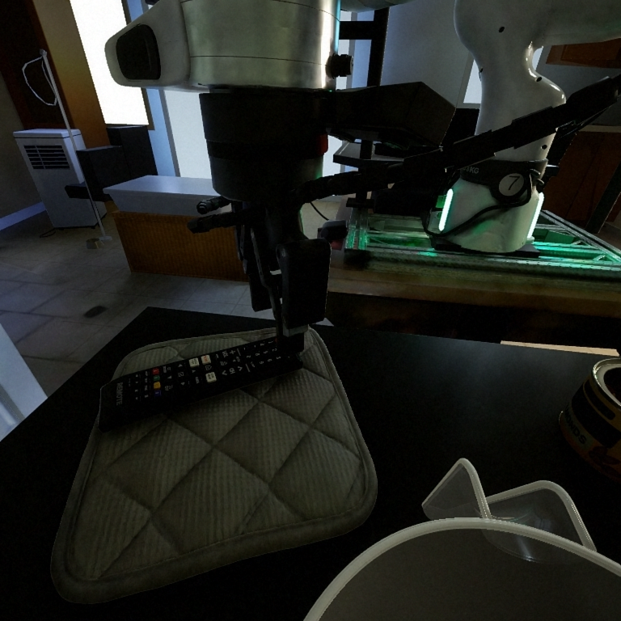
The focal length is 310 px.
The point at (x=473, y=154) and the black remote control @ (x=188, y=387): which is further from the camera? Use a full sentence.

Looking at the point at (x=473, y=154) and the black remote control @ (x=188, y=387), the one further back is the black remote control @ (x=188, y=387).

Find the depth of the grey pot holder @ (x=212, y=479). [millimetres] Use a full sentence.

The picture puts the grey pot holder @ (x=212, y=479) at a depth of 208 mm.

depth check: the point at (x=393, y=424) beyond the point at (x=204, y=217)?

Yes

